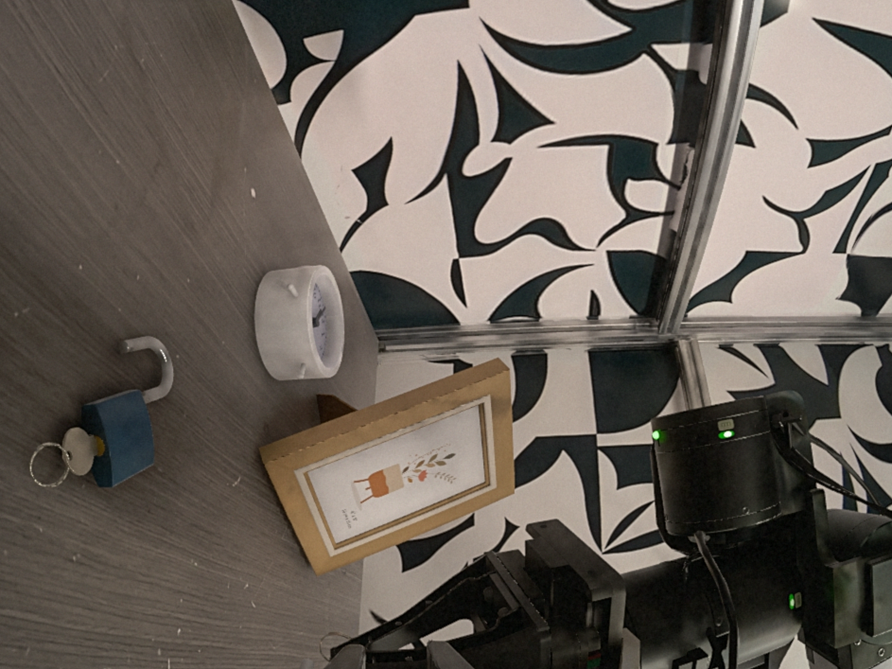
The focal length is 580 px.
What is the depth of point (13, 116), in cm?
17.7
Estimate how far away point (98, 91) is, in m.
0.227
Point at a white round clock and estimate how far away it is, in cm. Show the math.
Position in the image: (298, 301)
Edges: (296, 267), (302, 379)
Size in the image = √((302 - 296)² + (379 - 267)²) = 112 px
Physical size ≈ 8.4 cm
Depth = focal length · physical size / size in the image = 580 · 8.4 / 112 = 43.5 cm
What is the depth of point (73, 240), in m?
0.221
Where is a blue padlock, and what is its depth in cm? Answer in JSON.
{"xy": [127, 413], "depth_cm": 24.0}
